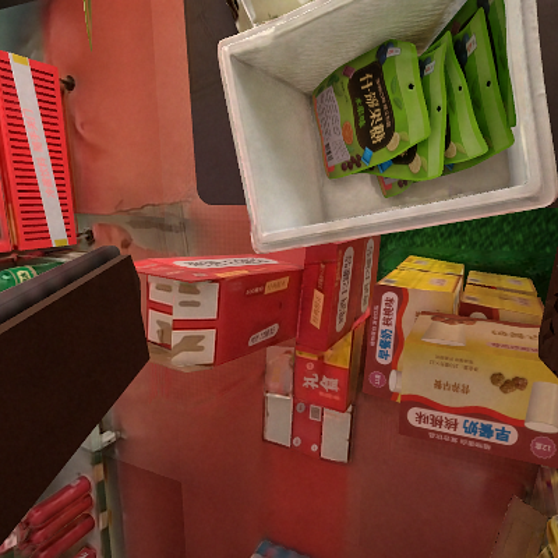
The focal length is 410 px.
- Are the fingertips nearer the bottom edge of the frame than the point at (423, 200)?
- Yes.
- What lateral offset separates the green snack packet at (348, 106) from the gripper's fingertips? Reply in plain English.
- Approximately 0.017 m to the right.
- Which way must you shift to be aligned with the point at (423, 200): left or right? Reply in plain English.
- It's right for the point at (423, 200).
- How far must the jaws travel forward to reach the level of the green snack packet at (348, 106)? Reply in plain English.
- That'd be 0.422 m.
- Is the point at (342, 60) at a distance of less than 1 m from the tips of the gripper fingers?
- yes
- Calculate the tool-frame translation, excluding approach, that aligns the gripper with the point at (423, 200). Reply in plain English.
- Move 0.111 m to the right and 0.044 m down.
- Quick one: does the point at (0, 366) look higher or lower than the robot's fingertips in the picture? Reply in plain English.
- In the picture, the point at (0, 366) appears lower than the robot's fingertips.
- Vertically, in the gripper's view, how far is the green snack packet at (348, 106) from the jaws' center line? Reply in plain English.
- You need 0.061 m up.
